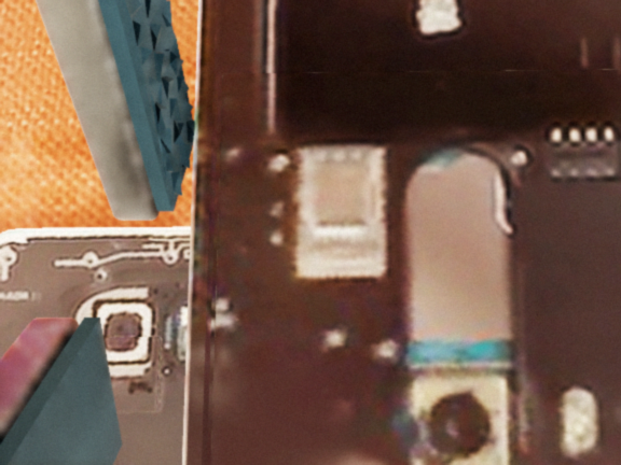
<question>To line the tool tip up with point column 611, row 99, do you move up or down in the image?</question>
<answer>Pointing the TCP at point column 611, row 99 means moving it in the image up.</answer>
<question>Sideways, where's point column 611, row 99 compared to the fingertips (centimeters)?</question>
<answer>The arm's lateral step to align the jaws with point column 611, row 99 is 2.1 cm right.</answer>
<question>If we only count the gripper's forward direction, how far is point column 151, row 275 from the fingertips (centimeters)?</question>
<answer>The forward distance from the fingertips along the gripper's axis to point column 151, row 275 is 7.6 cm.</answer>
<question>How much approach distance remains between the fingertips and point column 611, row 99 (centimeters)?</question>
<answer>The forward offset of point column 611, row 99 from the gripper's fingertips along the gripper's axis is 2.7 cm.</answer>
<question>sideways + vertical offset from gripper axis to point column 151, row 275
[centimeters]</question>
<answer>The alignment correction needed for point column 151, row 275 in the gripper's own frame is 6.6 cm left and 2.4 cm down.</answer>
